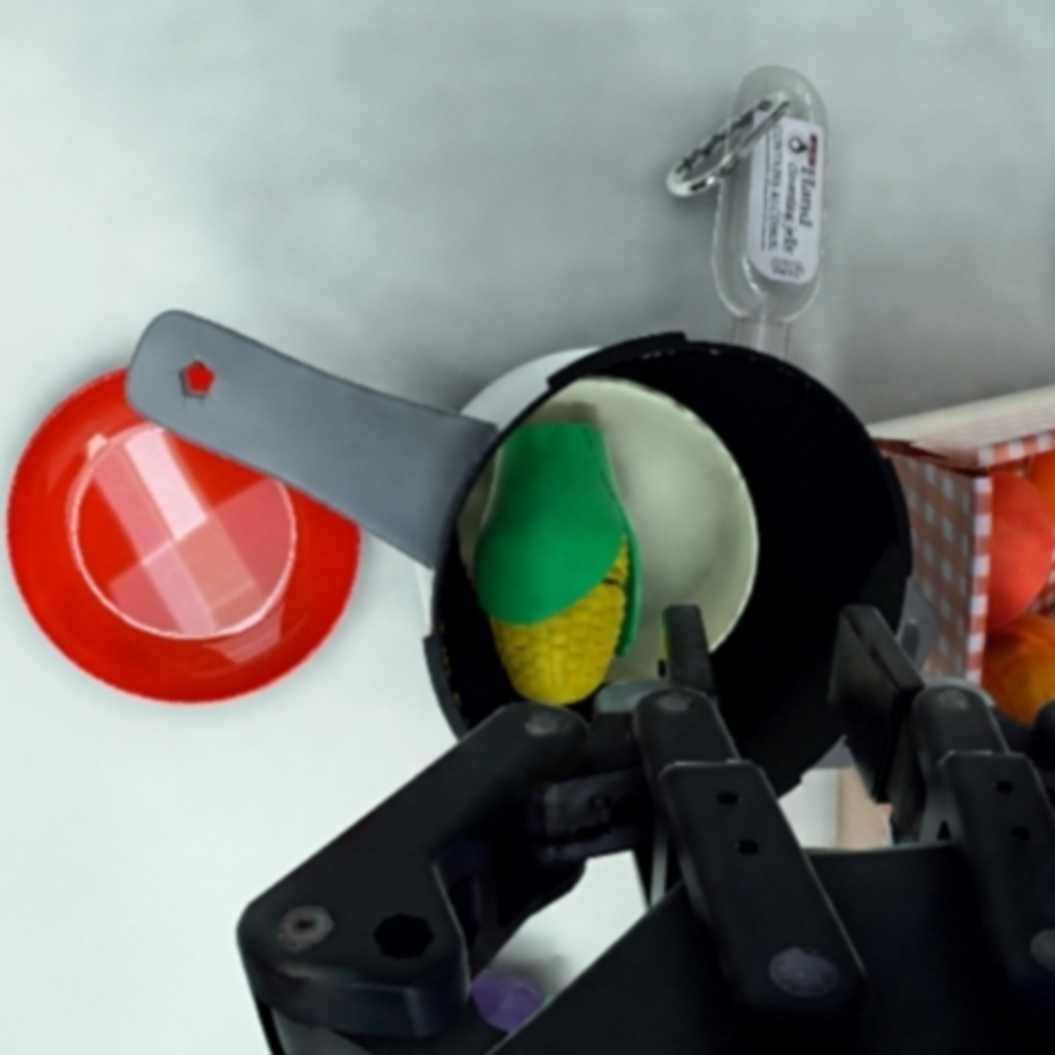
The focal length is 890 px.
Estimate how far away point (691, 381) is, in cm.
25.1
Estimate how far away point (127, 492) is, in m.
0.227
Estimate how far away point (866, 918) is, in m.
0.082
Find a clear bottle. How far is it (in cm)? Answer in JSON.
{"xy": [756, 234], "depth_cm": 23.9}
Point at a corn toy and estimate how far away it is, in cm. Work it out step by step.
Location: (573, 584)
Edges: (474, 563), (639, 563)
Apparent span = 639 - 474 = 165 px
True span ≈ 4.2 cm
Depth = focal length * true span / apparent span = 890 * 4.2 / 165 = 22.7 cm
